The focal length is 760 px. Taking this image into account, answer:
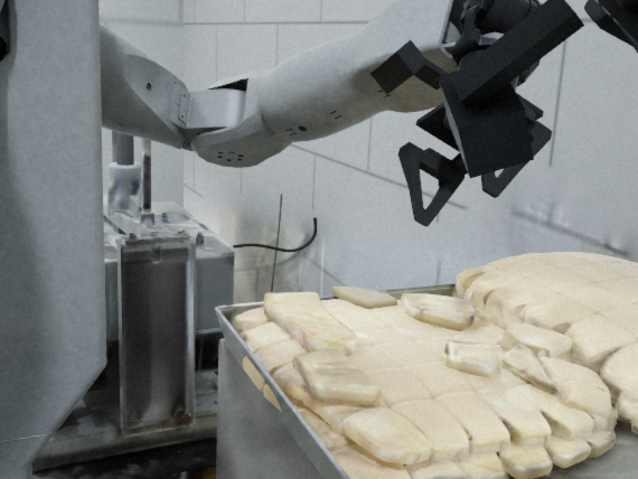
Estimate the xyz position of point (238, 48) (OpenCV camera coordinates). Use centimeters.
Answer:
(-25.4, -60.6, 241.1)

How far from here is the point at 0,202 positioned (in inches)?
21.37

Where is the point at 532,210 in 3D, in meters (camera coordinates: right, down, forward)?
(0.334, -0.045, 1.180)

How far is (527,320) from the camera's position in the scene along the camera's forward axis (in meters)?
0.730

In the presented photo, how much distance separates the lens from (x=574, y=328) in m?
0.691

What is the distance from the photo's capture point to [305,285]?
204.1 centimetres

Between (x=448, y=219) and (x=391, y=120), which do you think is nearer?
(x=448, y=219)

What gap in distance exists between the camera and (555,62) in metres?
1.112

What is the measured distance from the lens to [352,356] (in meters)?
0.640

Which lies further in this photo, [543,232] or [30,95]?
[543,232]

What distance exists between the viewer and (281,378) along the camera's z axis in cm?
61.5

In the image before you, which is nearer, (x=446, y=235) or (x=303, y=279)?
(x=446, y=235)

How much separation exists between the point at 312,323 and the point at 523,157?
1.393 feet

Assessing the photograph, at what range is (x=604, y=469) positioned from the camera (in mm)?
573

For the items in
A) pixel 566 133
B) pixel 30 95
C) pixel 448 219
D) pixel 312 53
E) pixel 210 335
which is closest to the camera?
pixel 30 95

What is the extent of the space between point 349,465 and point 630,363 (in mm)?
279

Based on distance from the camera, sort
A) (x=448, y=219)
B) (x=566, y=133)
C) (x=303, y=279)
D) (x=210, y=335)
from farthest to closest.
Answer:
1. (x=303, y=279)
2. (x=448, y=219)
3. (x=210, y=335)
4. (x=566, y=133)

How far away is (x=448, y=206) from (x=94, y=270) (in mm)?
912

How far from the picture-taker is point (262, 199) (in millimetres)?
2302

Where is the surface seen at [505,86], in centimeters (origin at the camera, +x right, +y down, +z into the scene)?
(6.9, -5.6, 27.8)

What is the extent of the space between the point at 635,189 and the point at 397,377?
0.551m

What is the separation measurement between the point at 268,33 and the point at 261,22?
6.4 cm
